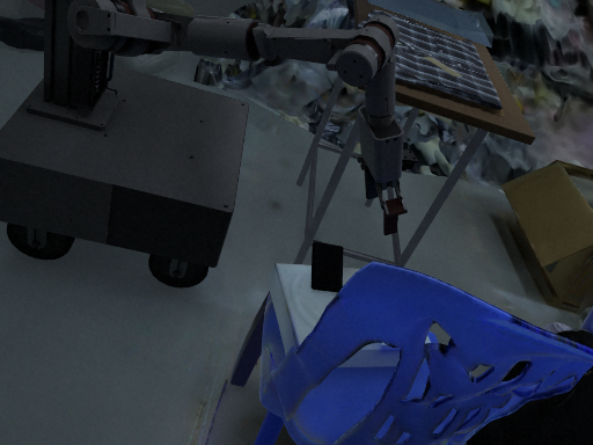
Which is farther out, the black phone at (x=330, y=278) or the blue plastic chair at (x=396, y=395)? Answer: The black phone
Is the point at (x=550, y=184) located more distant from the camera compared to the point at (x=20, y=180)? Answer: Yes
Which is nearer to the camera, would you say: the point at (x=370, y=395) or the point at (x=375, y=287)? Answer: The point at (x=375, y=287)
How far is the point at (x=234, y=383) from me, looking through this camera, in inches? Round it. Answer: 54 in
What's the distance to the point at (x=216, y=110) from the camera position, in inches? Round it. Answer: 63 in
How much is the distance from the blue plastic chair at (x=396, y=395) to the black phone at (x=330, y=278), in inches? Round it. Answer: 15 in
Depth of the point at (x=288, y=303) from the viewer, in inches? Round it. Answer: 39 in
